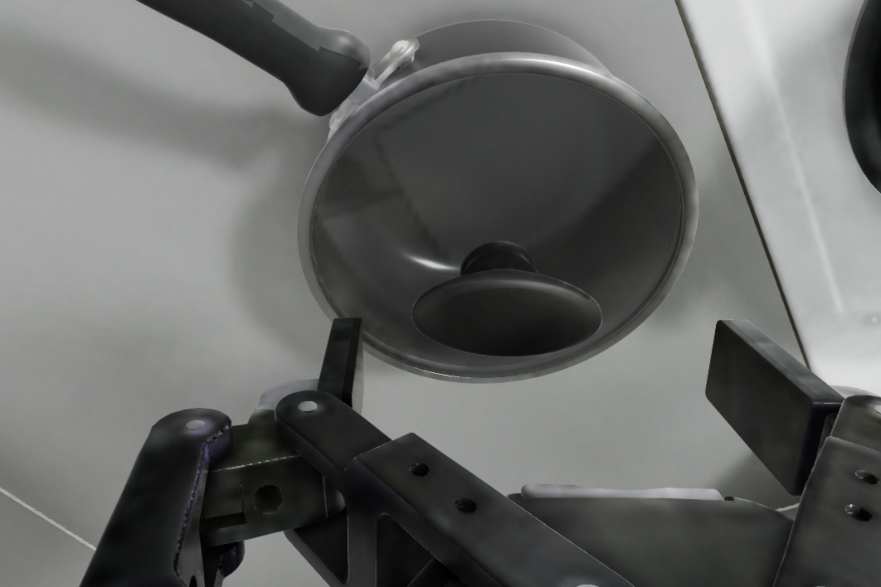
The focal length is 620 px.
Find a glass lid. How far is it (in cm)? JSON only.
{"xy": [536, 195], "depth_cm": 21.8}
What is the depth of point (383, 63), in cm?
23.7
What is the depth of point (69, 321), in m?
0.382
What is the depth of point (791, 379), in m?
0.122
